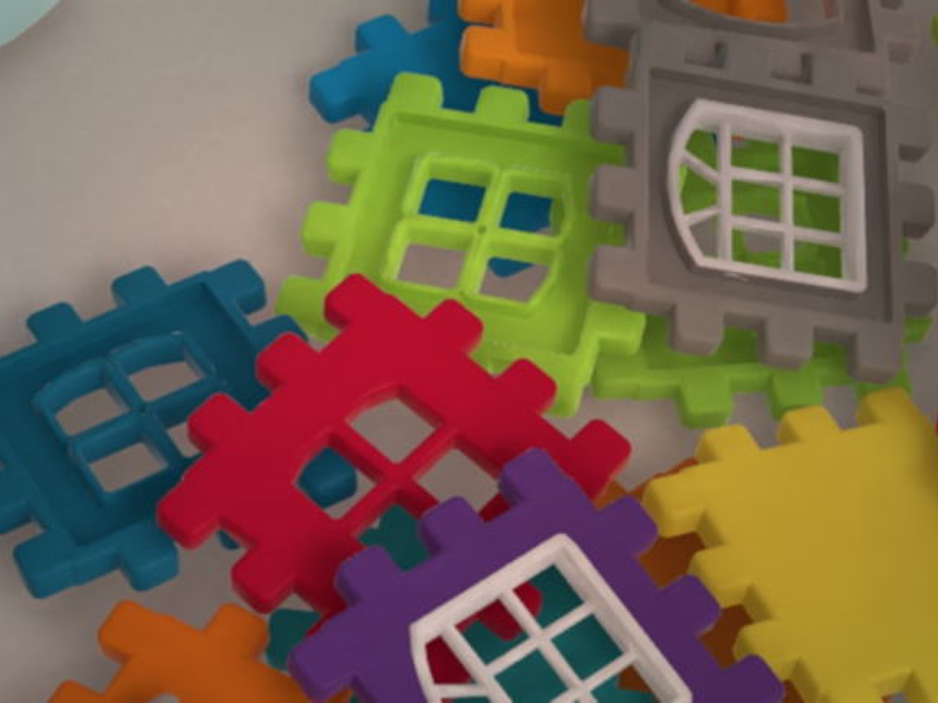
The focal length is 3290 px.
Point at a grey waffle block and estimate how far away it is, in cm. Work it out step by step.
Location: (802, 311)
Edge pixels: (589, 177), (929, 231)
Size in the image = sqrt((929 - 589)^2 + (231 - 177)^2) = 344 px
Physical size ≈ 5.6 cm
Distance from the camera = focal length * physical size / size in the image = 3290 * 5.6 / 344 = 53.6 cm
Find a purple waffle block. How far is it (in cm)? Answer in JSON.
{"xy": [547, 519], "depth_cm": 45.7}
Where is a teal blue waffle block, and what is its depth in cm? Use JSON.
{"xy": [171, 318], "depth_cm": 49.9}
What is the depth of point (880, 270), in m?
0.509
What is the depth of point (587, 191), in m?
0.514
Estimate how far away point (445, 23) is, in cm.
54.6
